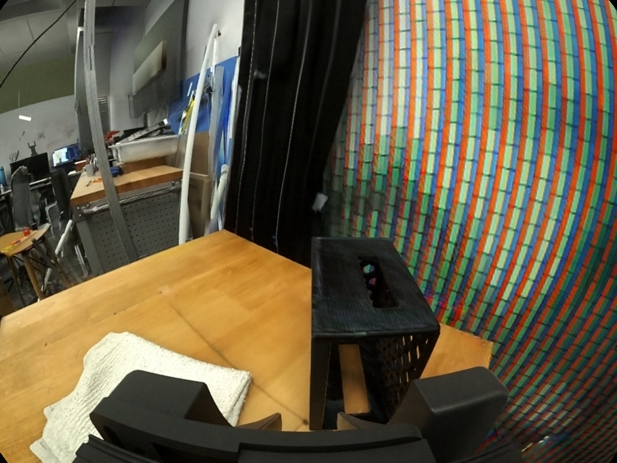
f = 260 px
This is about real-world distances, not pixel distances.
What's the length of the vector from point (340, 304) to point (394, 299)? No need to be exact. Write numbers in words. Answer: four centimetres
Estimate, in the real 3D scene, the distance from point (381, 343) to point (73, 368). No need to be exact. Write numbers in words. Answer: thirty-eight centimetres
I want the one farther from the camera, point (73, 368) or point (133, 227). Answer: point (133, 227)
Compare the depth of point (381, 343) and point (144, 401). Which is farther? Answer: point (381, 343)
